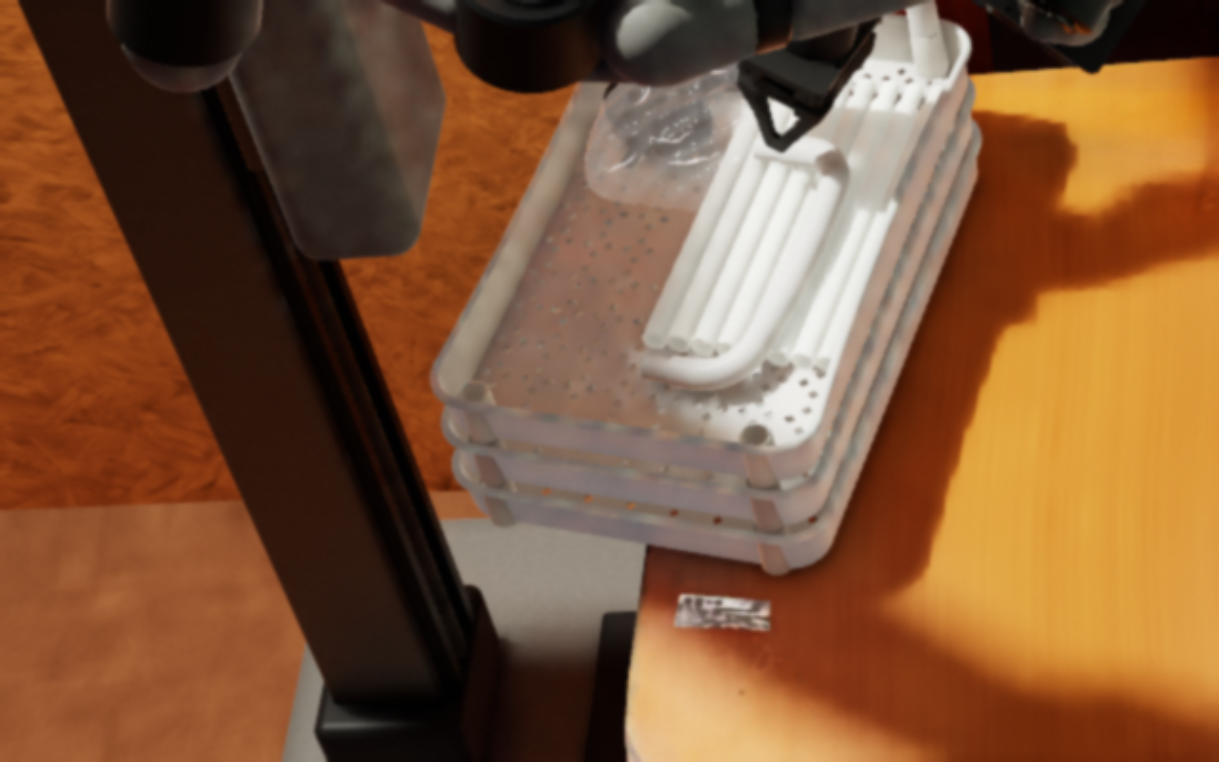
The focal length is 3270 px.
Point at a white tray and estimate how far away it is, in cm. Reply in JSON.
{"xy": [764, 448], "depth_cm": 212.9}
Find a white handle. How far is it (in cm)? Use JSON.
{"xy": [684, 374], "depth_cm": 220.8}
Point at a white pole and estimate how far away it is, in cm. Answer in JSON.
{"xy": [823, 322], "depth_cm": 222.5}
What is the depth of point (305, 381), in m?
2.468
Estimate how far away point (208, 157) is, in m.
2.291
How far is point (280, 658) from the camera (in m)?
3.217
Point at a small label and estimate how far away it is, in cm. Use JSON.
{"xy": [701, 616], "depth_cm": 220.6}
